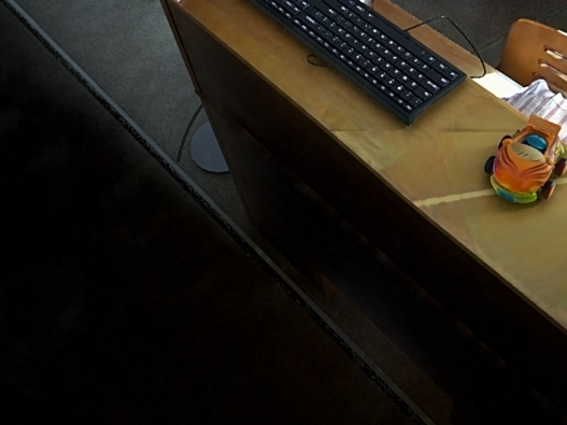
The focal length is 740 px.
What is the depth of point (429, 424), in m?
1.890
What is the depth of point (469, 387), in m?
1.654
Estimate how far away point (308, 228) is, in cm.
187.0
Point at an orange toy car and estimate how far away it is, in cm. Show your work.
Pixel: (530, 145)
Endpoints: (506, 197), (552, 121)
Size in pixels = √((552 − 506)² + (197 − 121)²) = 89 px
Real size ≈ 12.5 cm
Distance = focal length × real size ÷ size in pixels = 740 × 12.5 ÷ 89 = 103.9 cm
